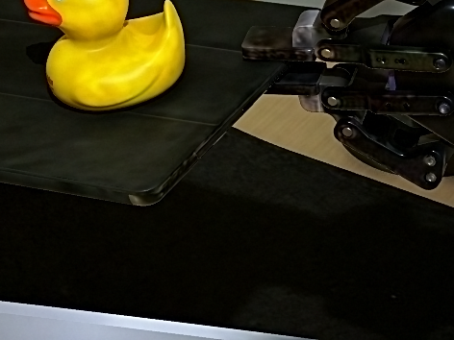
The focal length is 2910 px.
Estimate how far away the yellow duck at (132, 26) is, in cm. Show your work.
Actual size ~ 6.7 cm
Edge pixels: (50, 51), (177, 13)
Apparent size = sqrt((177 - 50)**2 + (51 - 13)**2) = 133 px
Depth = focal length * actual size / apparent size = 2910 * 6.7 / 133 = 146.6 cm
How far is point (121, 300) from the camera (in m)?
1.813
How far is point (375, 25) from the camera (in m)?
1.438
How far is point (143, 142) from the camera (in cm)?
140.6
